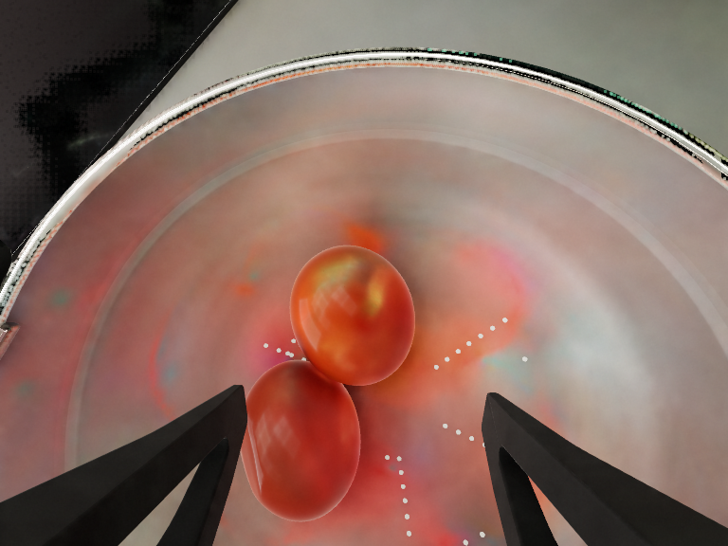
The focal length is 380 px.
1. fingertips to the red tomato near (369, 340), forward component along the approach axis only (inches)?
The red tomato near (369, 340): 1.4 inches.
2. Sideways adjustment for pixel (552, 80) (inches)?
Best guess: 1.7 inches to the right.
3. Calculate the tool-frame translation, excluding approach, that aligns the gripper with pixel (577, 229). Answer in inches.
In the gripper's frame, pointing the fingers straight at pixel (577, 229) calls for a shift of 2.9 inches to the right and 1.7 inches up.
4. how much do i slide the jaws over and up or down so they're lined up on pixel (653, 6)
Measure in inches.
Just 6.4 inches to the right and 5.5 inches up.
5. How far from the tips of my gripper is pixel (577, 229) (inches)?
roughly 3.8 inches
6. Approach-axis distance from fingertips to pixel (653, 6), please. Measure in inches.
6.9 inches in the pointing direction.
